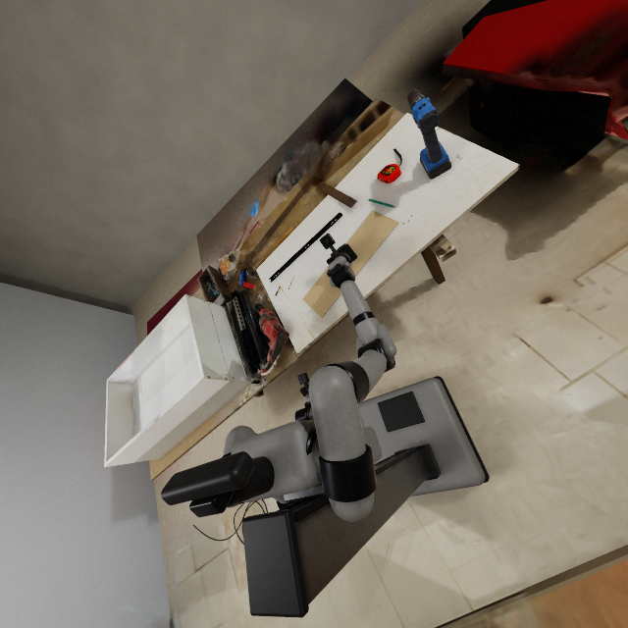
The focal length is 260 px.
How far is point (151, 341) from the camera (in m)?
1.329
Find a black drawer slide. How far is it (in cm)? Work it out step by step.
Pixel: (301, 250)
Opposite edges: (270, 280), (341, 213)
Size in the image = sqrt((341 - 270)^2 + (280 - 213)^2) = 98 px
Real size ≈ 43.9 cm
Distance = focal length * real size / size in the image = 260 * 43.9 / 98 = 116.5 cm
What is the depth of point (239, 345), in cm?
120.8
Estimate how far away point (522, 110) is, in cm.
137.4
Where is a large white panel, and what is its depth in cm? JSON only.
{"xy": [425, 224], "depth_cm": 89.6}
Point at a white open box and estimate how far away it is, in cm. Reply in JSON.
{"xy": [143, 397], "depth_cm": 139.3}
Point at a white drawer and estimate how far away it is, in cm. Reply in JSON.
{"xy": [239, 383], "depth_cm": 112.7}
